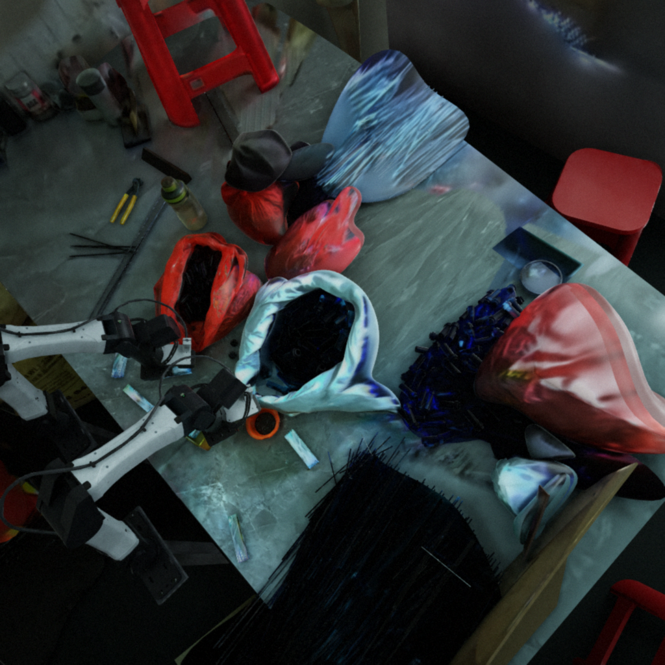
Q1. I want the one farther from the camera, point (284, 401) or the bluish-white sticks seen at (377, 148).
a. point (284, 401) b. the bluish-white sticks seen at (377, 148)
A1. b

Q2. The grey cylinder seen at (86, 78) or the red bag seen at (319, 228): which one is farther away from the camera?
a. the red bag b. the grey cylinder
A2. b

Q3. Point (282, 223) or point (514, 95): which one is nearer the camera?
a. point (514, 95) b. point (282, 223)
A3. b

Q4. Which one is deeper in the image, point (620, 203) or point (510, 115)?
a. point (510, 115) b. point (620, 203)
A4. a

Q5. Depth of point (84, 432) from the viewer?
a. 1034cm b. 518cm c. 130cm d. 259cm
A5. c

Q6. How far do you reckon point (282, 223) is from the grey cylinder seen at (86, 78)?
a. 126cm b. 86cm
A6. b

Q7. Estimate the distance that separates the bluish-white sticks seen at (377, 148) and point (121, 472).
a. 109cm b. 183cm c. 307cm d. 65cm
A7. a

Q8. what is distance of point (121, 472) to the camera
a. 83cm b. 57cm
A8. a

